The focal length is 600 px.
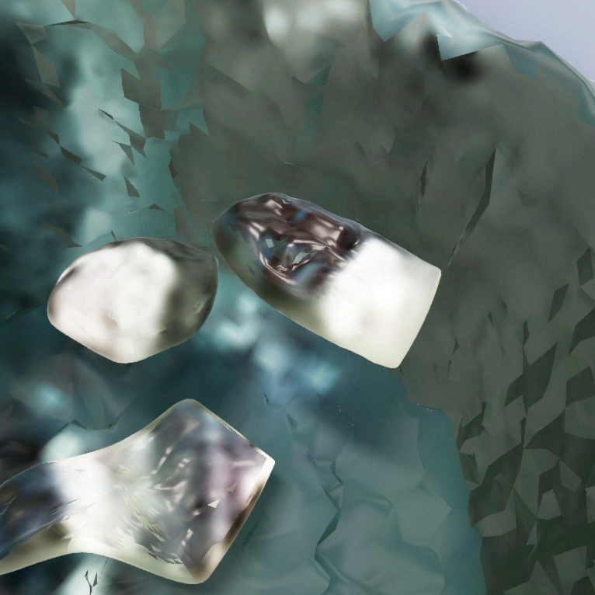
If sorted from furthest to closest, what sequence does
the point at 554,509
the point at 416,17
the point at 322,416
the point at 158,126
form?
the point at 322,416 → the point at 158,126 → the point at 554,509 → the point at 416,17

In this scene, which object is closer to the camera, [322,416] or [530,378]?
[530,378]

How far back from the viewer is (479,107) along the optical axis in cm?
14.0

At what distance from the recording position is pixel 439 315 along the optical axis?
0.192 m

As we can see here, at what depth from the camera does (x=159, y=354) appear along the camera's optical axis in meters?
0.222

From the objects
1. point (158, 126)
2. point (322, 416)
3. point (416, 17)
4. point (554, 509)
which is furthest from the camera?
point (322, 416)

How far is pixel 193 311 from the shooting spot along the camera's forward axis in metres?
0.163

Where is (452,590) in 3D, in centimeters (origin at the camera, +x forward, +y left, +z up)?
(18.4, -4.7, -8.9)

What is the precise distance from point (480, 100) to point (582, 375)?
0.236 ft

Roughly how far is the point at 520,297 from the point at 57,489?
134 millimetres

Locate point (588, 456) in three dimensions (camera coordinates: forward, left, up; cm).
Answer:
(14.5, -7.2, -3.9)

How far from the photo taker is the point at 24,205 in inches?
7.29

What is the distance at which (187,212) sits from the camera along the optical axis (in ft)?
0.710

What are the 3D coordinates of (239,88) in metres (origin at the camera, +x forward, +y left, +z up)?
(0.172, 0.017, 0.060)

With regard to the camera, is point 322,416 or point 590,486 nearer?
point 590,486

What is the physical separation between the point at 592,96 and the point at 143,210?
0.484 feet

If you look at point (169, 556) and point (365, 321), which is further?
point (169, 556)

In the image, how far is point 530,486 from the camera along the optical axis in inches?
6.65

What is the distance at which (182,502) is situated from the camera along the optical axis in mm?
167

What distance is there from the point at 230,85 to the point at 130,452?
0.108 metres

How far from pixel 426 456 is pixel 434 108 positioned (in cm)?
11.8

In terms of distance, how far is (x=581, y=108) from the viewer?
12.5cm

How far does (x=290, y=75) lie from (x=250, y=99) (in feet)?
0.057
